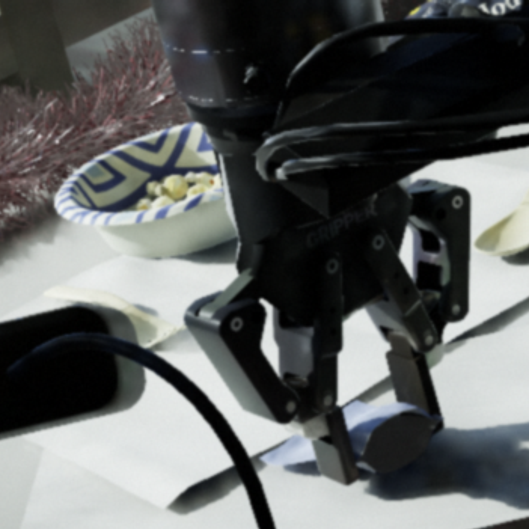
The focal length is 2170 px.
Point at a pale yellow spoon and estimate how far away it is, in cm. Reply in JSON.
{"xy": [505, 240], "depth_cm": 114.1}
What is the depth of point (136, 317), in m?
1.16
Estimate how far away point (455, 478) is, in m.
0.93
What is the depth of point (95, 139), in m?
1.37
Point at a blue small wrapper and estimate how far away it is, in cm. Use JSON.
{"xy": [389, 430], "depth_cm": 96.6}
